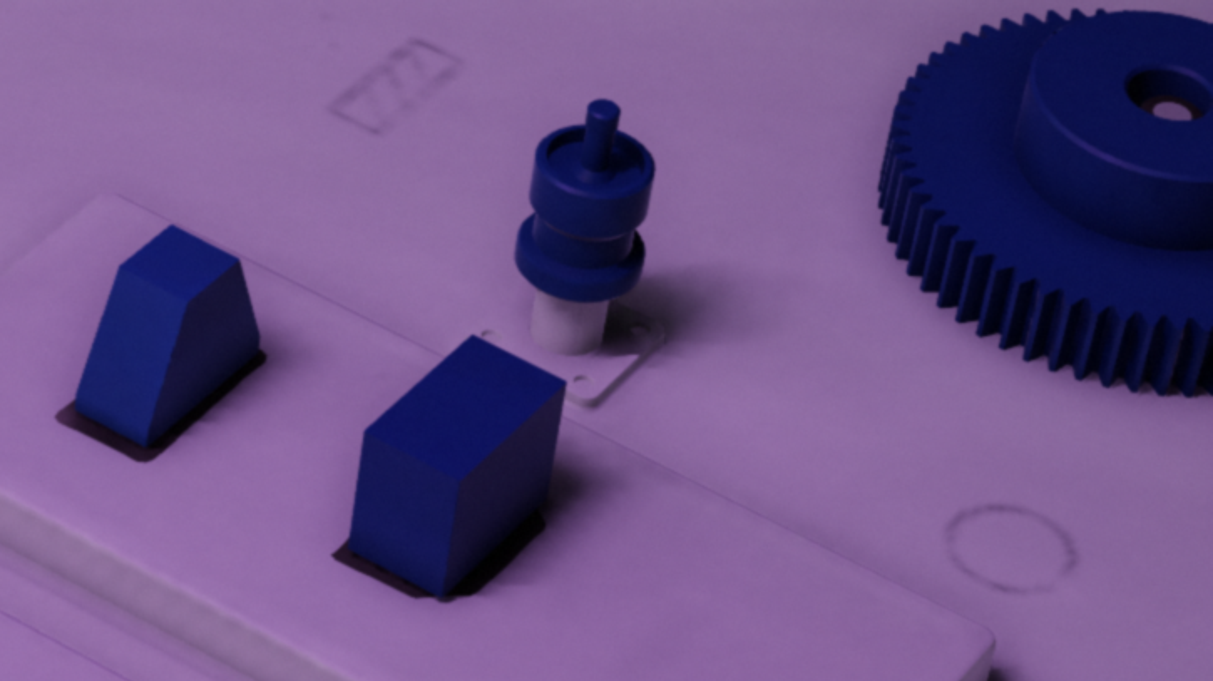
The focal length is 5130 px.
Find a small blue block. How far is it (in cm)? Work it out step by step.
Position in the image: (169, 293)
Opposite edges: (123, 435), (219, 249)
Size in pixels = sqrt((219 - 123)^2 + (435 - 249)^2) = 209 px
Actual size ≈ 2.2 cm
Distance from the camera = focal length * actual size / size in pixels = 5130 * 2.2 / 209 = 54.0 cm
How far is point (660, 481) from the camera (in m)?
0.558
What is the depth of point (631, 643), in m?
0.538
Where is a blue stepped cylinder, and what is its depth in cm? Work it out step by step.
Position in the image: (593, 233)
Opposite edges: (570, 301), (610, 100)
Size in pixels = sqrt((610 - 570)^2 + (301 - 100)^2) = 205 px
Actual size ≈ 2.4 cm
Distance from the camera = focal length * actual size / size in pixels = 5130 * 2.4 / 205 = 60.1 cm
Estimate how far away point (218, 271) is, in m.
0.550
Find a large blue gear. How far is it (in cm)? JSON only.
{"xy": [1058, 218], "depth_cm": 59.9}
